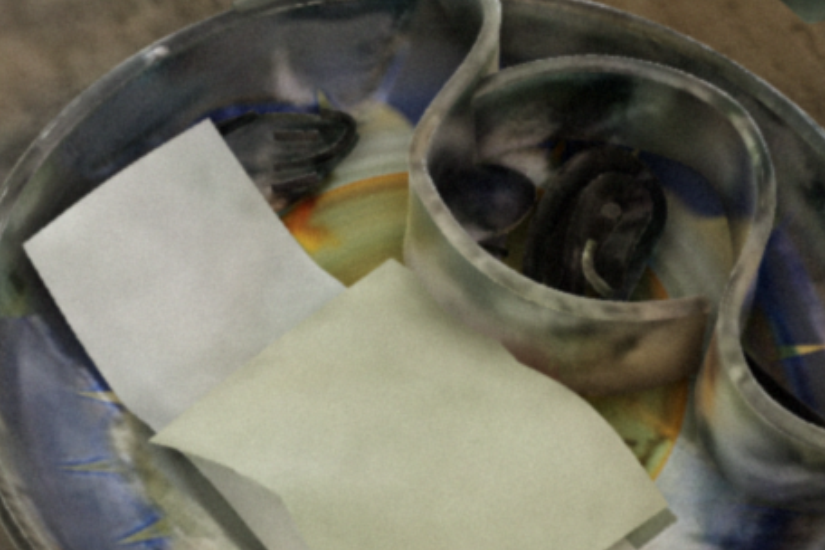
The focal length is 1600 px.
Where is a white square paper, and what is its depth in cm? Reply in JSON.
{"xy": [185, 295], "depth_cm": 49.6}
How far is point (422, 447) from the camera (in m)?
0.45
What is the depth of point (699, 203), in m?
0.51
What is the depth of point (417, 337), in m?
0.48
